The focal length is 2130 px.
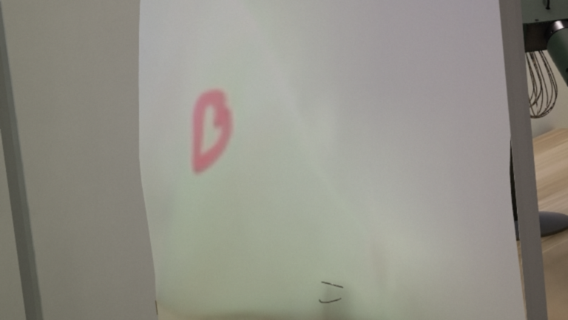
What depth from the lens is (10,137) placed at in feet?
8.346

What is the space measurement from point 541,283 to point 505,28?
254mm

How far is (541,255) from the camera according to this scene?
6.830 feet

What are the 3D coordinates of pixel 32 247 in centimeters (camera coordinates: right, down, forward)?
(-30.4, 10.6, 257.5)

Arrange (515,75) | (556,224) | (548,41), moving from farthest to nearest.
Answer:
(556,224), (548,41), (515,75)

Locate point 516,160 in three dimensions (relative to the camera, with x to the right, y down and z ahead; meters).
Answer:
(0.225, 0.000, 2.062)

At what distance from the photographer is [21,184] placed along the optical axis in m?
2.557

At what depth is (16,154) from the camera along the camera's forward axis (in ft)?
8.364

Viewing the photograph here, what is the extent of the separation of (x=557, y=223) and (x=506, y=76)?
69.9 centimetres

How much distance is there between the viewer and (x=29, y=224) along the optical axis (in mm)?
2570

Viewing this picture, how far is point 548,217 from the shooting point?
2.743 metres

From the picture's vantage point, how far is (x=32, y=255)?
257.6 cm

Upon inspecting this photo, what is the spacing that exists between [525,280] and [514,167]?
0.373 feet

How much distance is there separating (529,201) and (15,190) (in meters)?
0.744

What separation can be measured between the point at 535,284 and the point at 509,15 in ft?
0.869

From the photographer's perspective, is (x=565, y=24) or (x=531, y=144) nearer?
(x=531, y=144)

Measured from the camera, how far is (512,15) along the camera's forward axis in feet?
6.666

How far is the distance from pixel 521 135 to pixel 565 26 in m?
0.408

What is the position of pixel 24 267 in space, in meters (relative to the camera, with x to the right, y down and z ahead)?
(-0.313, 0.129, 2.575)

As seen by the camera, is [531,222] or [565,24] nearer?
[531,222]

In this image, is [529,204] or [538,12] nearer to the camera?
[529,204]

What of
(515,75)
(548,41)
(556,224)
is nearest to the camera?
(515,75)

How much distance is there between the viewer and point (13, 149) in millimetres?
2546
